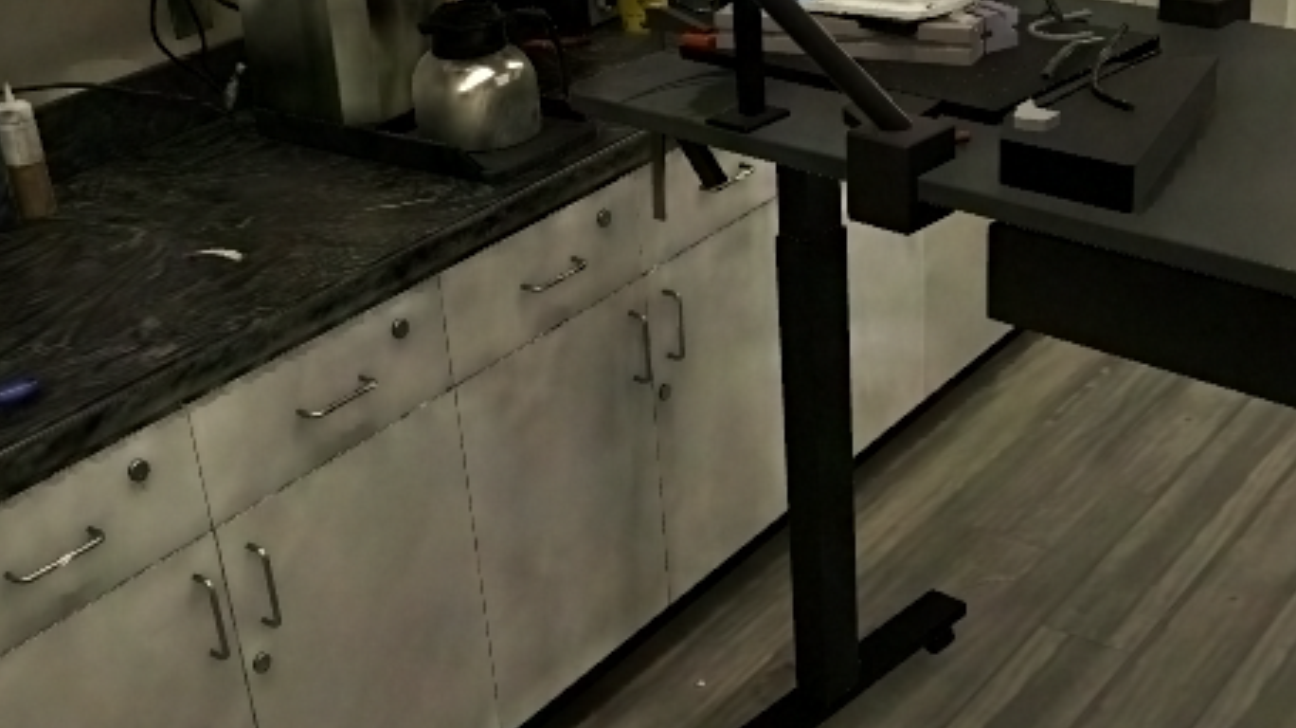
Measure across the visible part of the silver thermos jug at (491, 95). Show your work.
True size ~ 16.5 cm
Edge pixels: (491, 19), (491, 150)
Size in pixels = 150 - 19 = 131 px
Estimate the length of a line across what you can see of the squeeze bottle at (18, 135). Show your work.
True size ~ 17.2 cm
Edge pixels: (5, 82), (39, 218)
Size in pixels = sqrt((39 - 5)**2 + (218 - 82)**2) = 140 px
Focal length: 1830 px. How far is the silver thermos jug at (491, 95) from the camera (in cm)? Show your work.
Distance = focal length * true size / size in pixels = 1830 * 16.5 / 131 = 230.5 cm
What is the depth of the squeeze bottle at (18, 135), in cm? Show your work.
Distance = focal length * true size / size in pixels = 1830 * 17.2 / 140 = 224.8 cm
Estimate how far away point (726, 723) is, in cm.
275.7
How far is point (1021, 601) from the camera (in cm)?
298.9
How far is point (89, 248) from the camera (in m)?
2.239
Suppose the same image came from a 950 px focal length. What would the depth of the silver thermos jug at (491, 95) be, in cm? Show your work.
Distance = focal length * true size / size in pixels = 950 * 16.5 / 131 = 119.7 cm
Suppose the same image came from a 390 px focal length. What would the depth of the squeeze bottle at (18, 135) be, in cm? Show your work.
Distance = focal length * true size / size in pixels = 390 * 17.2 / 140 = 47.9 cm
